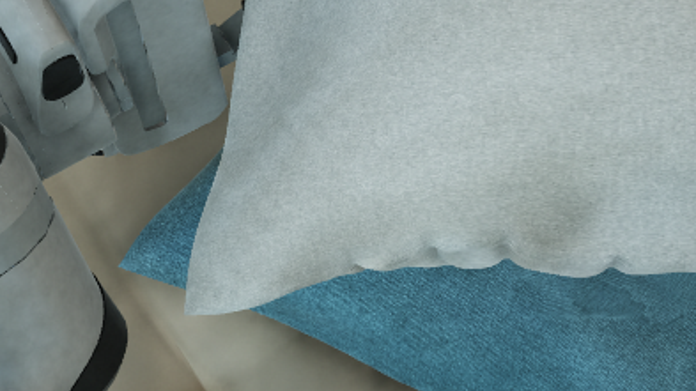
Which is further into the scene, the point at [89, 57] or the point at [227, 340]? Tell me briefly.
Answer:
The point at [227, 340] is the farther one.
What is the depth value of the point at [124, 305]? Tell me briefly.
Answer:
Approximately 1208mm.
Is the gap between the camera and the point at [154, 39] smaller than 2000mm? (Y/N)
Answer:
Y
What's the spatial distance between the point at [89, 57] and the point at [544, 22]? Tell me briefly.
Answer:
They're about 238mm apart.
